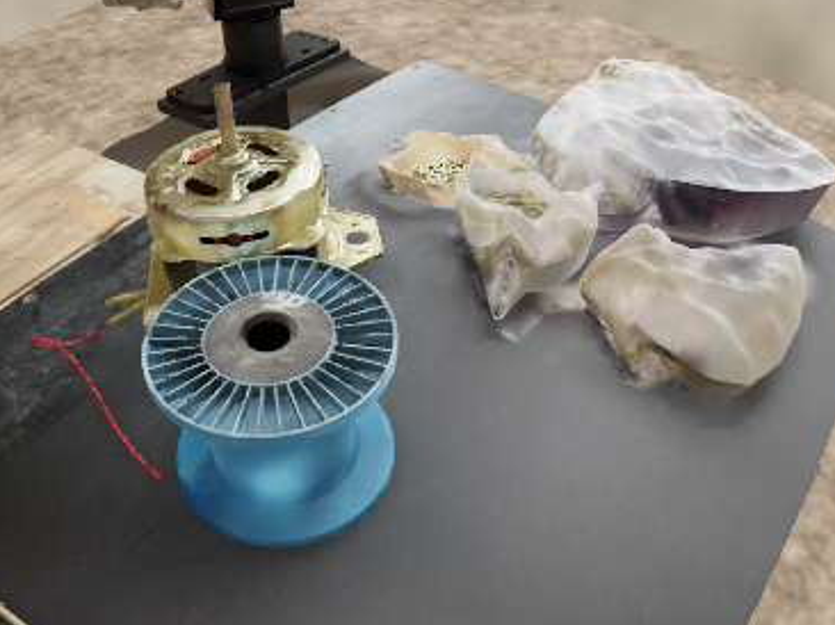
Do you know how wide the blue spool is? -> 10.0 centimeters.
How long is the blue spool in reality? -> 15.5 centimeters.
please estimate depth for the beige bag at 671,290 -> 44.6 centimeters.
